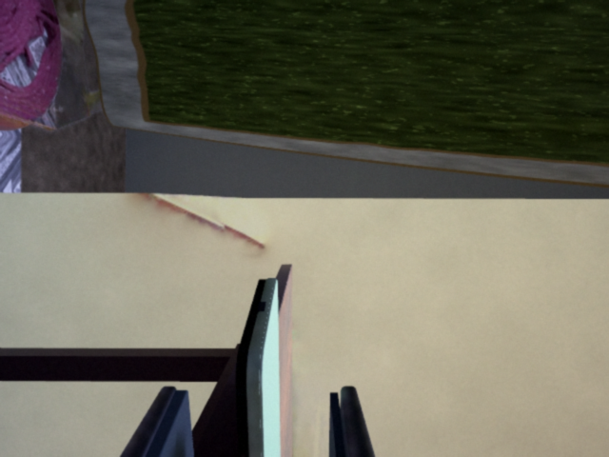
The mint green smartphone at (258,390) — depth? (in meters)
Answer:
0.129
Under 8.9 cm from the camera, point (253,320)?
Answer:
no
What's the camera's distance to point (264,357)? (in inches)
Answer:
5.3
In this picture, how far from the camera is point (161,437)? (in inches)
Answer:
3.6
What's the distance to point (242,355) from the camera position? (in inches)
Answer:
5.2
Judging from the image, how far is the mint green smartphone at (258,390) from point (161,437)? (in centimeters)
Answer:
4.1
